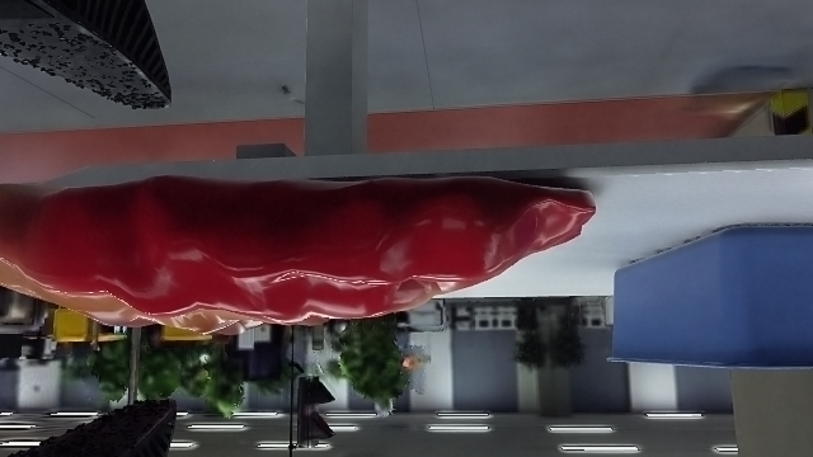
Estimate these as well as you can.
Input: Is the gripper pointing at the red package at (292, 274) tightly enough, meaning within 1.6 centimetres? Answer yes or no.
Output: no
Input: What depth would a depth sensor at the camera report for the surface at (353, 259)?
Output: roughly 21.2 centimetres
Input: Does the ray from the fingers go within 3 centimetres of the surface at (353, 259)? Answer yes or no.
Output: no
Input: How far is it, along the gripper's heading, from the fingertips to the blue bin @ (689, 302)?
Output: roughly 20.8 centimetres
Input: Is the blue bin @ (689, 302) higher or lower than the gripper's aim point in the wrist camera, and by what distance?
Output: 2.9 centimetres down
